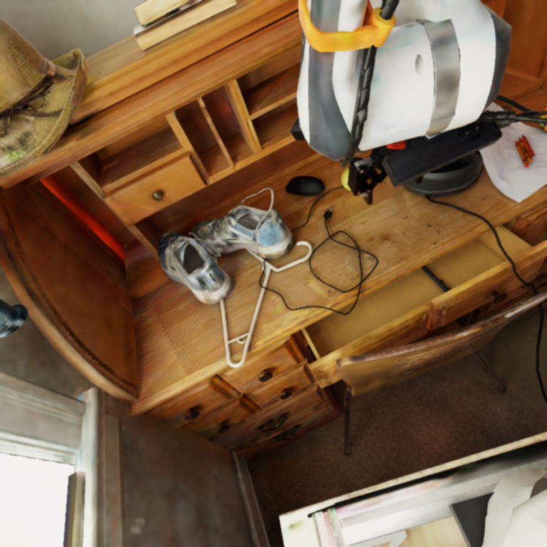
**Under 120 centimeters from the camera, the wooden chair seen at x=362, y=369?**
Yes

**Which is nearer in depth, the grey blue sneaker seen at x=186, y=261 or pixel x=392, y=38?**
Pixel x=392, y=38

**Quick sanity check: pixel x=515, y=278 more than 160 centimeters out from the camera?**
No

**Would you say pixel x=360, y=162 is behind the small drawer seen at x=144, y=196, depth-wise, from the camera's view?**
No

